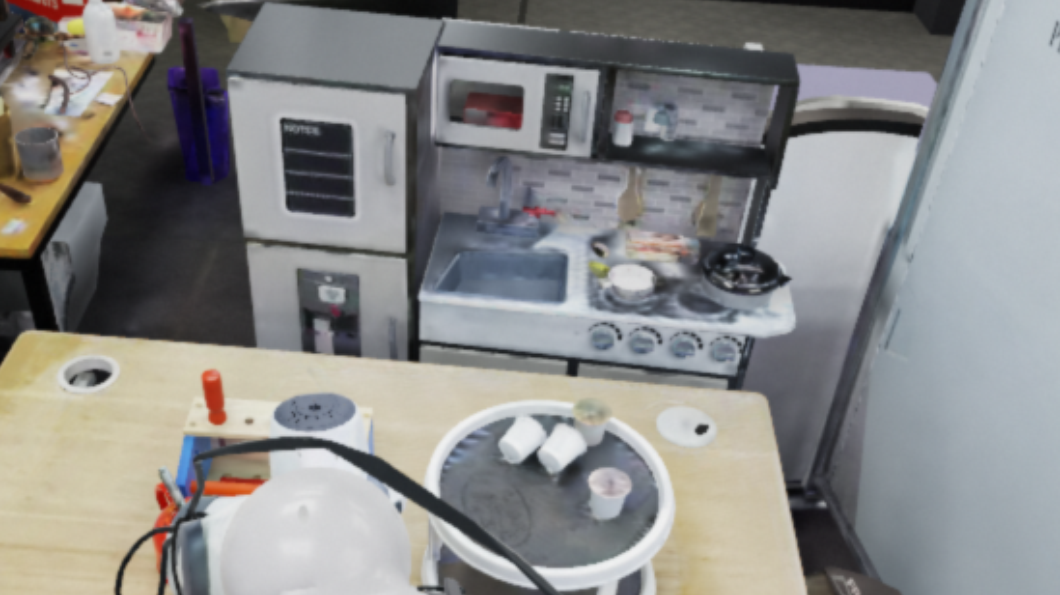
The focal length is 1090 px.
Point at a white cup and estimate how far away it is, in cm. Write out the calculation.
Pixel: (609, 505)
Edge pixels: (610, 467), (610, 517)
Size in pixels = 517 - 467 = 50 px
True size ≈ 5.9 cm
Depth = focal length · true size / size in pixels = 1090 · 5.9 / 50 = 128.6 cm
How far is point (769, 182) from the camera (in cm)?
185.8
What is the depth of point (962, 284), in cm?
199.1
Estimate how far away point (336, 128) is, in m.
1.69
